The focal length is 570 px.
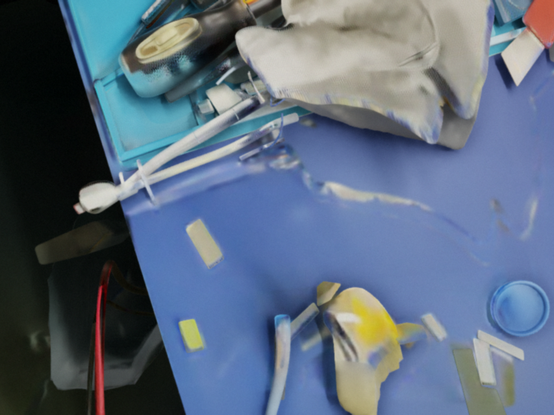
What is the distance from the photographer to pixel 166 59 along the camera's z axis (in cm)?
28.5

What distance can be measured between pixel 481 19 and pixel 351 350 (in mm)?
171

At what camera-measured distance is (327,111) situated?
11.16 inches

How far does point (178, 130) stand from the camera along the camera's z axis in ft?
1.008

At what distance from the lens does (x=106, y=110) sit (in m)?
0.303

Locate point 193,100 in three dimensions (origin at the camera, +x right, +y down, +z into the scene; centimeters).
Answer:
(-4.5, -5.7, 30.4)

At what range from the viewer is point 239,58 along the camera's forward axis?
0.297 m

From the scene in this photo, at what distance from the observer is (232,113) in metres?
0.295

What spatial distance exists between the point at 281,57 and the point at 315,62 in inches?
0.67

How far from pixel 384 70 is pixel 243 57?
0.069 metres

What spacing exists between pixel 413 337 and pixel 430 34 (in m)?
0.149

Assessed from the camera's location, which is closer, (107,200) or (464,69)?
(464,69)

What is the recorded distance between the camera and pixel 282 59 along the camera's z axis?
0.909 ft

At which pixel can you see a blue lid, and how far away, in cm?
[525,301], 30.7 cm

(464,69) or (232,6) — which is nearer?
(464,69)

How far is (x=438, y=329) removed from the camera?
30.7cm

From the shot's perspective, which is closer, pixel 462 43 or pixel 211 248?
pixel 462 43

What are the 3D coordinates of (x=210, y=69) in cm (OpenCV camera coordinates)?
(-3.5, -7.2, 29.6)
